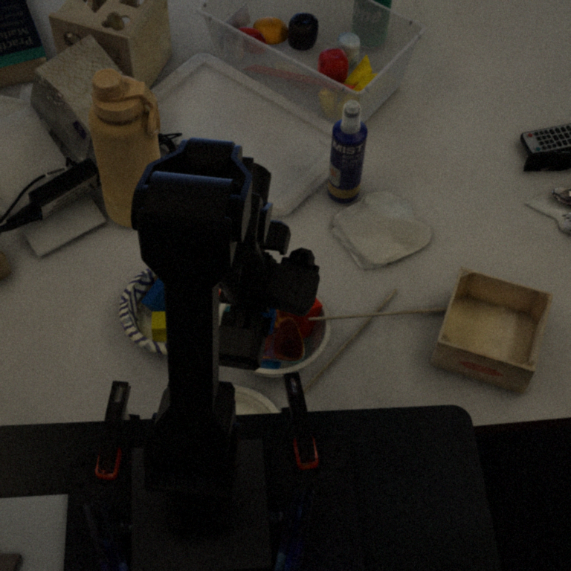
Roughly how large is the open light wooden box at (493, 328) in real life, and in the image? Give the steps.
True size ≈ 14.5 cm
Endpoints: (478, 379), (509, 280)
Size in pixels = √((509 − 478)² + (379 − 280)²) = 104 px
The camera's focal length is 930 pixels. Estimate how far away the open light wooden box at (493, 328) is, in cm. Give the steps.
Depth = focal length × true size / size in pixels = 930 × 14.5 / 104 = 129.7 cm
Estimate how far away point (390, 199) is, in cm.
143.6
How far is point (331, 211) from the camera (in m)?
1.422
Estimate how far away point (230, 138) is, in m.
1.492
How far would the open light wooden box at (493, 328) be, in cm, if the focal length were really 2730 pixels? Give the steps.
Depth = focal length × true size / size in pixels = 2730 × 14.5 / 104 = 380.6 cm
